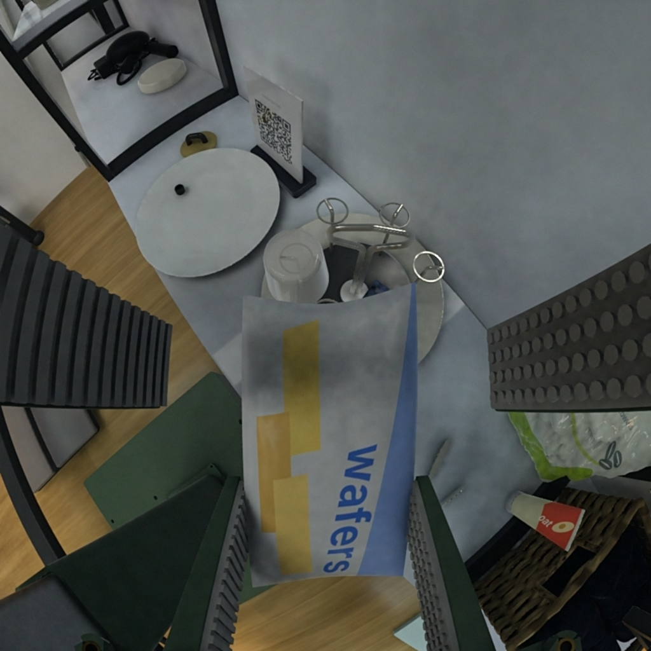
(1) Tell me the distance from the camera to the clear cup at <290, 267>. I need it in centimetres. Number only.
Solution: 34.1
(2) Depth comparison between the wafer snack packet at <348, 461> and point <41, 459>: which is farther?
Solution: point <41, 459>
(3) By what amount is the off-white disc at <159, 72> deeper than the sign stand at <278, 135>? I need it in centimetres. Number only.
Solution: 14.6
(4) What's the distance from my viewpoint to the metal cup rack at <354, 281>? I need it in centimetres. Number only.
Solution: 41.4
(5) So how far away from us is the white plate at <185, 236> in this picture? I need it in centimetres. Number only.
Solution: 51.4
